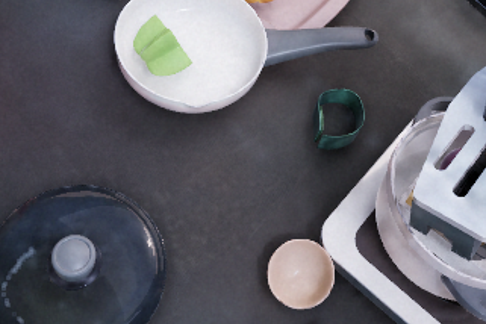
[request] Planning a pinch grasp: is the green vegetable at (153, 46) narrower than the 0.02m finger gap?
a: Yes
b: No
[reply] b
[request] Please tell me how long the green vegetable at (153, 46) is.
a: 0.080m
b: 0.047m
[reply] b
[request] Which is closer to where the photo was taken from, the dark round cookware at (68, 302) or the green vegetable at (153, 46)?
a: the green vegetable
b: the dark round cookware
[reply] b
